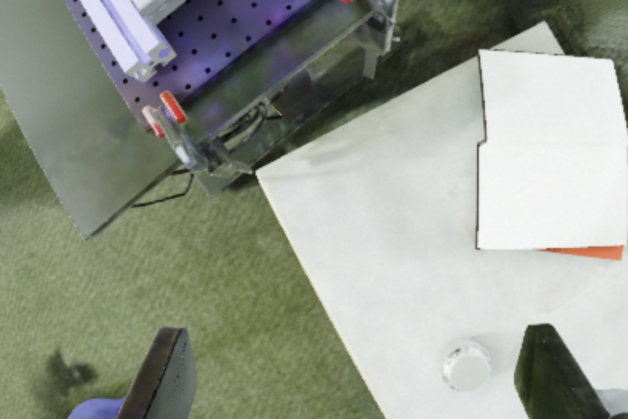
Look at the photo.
How much do the fingers need to go left or right to get in line with pixel x=290, y=70, in cm?
=> 4.7 cm to the left
What distance is pixel x=214, y=5 from the robot's fingertips, in cm?
=> ~40.7 cm
How much reach is still needed along the approach axis to get level with pixel x=290, y=70, in cm?
=> ~35.9 cm
How much do I need to move up or down, in my own frame, to center the gripper on pixel x=290, y=70, in cm?
=> 2.7 cm up
